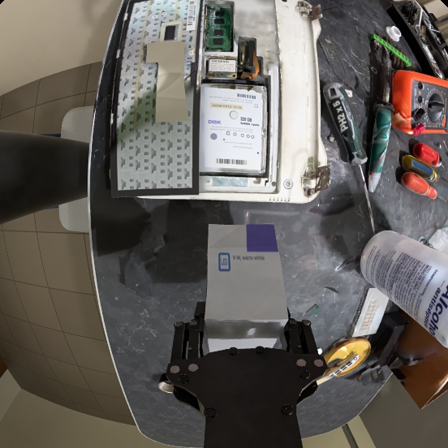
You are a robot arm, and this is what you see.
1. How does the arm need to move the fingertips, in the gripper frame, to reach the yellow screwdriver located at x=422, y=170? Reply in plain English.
Getting the fingertips onto the yellow screwdriver located at x=422, y=170 requires moving 28.5cm right, 13.1cm up and 11.3cm forward.
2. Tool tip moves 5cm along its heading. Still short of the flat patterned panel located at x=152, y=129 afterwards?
yes
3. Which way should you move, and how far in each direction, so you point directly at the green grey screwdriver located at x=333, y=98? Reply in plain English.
For a straight-on approach to the green grey screwdriver located at x=333, y=98, shift the end effector 10.7cm right and 19.4cm up.
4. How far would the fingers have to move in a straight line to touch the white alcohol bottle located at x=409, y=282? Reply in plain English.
Measured at the fingertips, my distance to the white alcohol bottle located at x=409, y=282 is 19.1cm.
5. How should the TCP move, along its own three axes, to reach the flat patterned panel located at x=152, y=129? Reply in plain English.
Measured from the fingertips in the gripper's own frame, the flat patterned panel located at x=152, y=129 lies 8.6cm left, 14.8cm up and 7.7cm forward.
